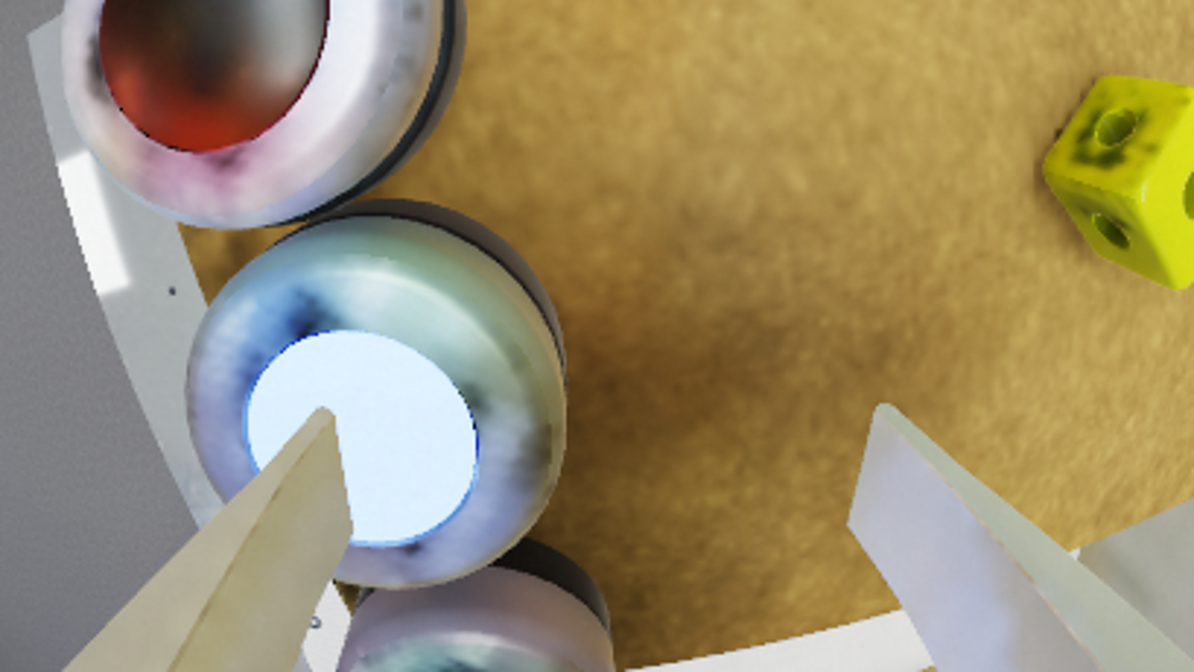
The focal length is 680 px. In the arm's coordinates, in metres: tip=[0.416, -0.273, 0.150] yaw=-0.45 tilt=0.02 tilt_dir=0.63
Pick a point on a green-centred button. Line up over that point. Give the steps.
Green-centred button: at (561, 612)
Where the gripper would land: (580, 303)
Error right in the picture ≈ -0.004 m
Error up in the picture ≈ -0.065 m
Picture right, in the arm's axes = (cos(yaw), sin(yaw)) = (cos(-0.45), sin(-0.45)) = (0.900, -0.435)
Picture up, in the arm's axes = (-sin(yaw), cos(yaw)) = (0.435, 0.900)
Move = error right × picture right + error up × picture up = -0.004 × (0.900, -0.435) + (-0.065) × (0.435, 0.900) = (-0.032, -0.057) m
New position = tip + move = (0.416, -0.273) + (-0.032, -0.057) = (0.384, -0.330) m
Distance to move = √((-0.032)² + (-0.057)²) = 0.065 m
Lined up to begin with (within 0.02 m)? 0.065 ≥ 0.02, so no
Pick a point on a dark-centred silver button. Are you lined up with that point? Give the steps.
Dark-centred silver button: at (386, 4)
Where the gripper would land: (580, 303)
Error right in the picture ≈ -0.031 m
Error up in the picture ≈ 0.057 m
Picture right, in the arm's axes = (cos(yaw), sin(yaw)) = (cos(-0.45), sin(-0.45)) = (0.900, -0.435)
Picture up, in the arm's axes = (-sin(yaw), cos(yaw)) = (0.435, 0.900)
Move = error right × picture right + error up × picture up = -0.031 × (0.900, -0.435) + 0.057 × (0.435, 0.900) = (-0.003, 0.065) m
New position = tip + move = (0.416, -0.273) + (-0.003, 0.065) = (0.413, -0.208) m
Distance to move = √((-0.003)² + 0.065²) = 0.065 m
Lined up (within 0.02 m)? 0.065 ≥ 0.02, so no
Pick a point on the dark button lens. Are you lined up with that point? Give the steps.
Dark button lens: at (249, 13)
Where the gripper would land: (580, 303)
Error right in the picture ≈ -0.051 m
Error up in the picture ≈ 0.057 m
Picture right, in the arm's axes = (cos(yaw), sin(yaw)) = (cos(-0.45), sin(-0.45)) = (0.900, -0.435)
Picture up, in the arm's axes = (-sin(yaw), cos(yaw)) = (0.435, 0.900)
Move = error right × picture right + error up × picture up = -0.051 × (0.900, -0.435) + 0.057 × (0.435, 0.900) = (-0.021, 0.073) m
New position = tip + move = (0.416, -0.273) + (-0.021, 0.073) = (0.395, -0.200) m
Distance to move = √((-0.021)² + 0.073²) = 0.076 m
Lined up (within 0.02 m)? 0.076 ≥ 0.02, so no
